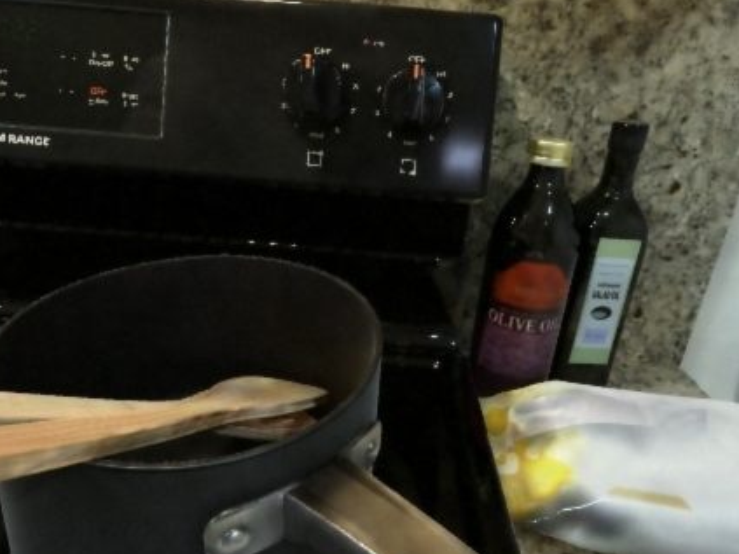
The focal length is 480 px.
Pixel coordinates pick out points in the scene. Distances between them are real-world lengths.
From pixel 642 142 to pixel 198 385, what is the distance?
40.6 cm

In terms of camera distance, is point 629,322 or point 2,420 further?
point 629,322

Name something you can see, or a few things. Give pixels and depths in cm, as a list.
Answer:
- white plastic bag [559, 458]: 34.4 cm
- olive oil bottle [523, 240]: 40.3 cm
- stove knob [311, 79]: 33.3 cm

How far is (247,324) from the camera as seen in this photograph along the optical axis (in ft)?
1.086

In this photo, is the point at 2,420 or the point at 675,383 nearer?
the point at 2,420

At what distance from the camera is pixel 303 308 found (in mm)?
315

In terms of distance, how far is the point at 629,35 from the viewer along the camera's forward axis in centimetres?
42.2

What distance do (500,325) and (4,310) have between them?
0.453 meters

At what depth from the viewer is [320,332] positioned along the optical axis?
0.314 metres

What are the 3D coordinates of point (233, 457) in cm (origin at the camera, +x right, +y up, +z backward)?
(-4.5, -5.9, -16.4)

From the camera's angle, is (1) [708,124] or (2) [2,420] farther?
(1) [708,124]

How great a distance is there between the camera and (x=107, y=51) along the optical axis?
1.194 feet

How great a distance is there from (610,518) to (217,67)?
41.9cm

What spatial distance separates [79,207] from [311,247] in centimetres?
22.9

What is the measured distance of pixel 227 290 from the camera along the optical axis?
32.0 centimetres

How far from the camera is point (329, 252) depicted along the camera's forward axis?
42.6cm

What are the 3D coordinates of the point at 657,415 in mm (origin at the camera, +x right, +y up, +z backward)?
(211, -100, -356)

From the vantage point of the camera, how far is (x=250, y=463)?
0.167 meters
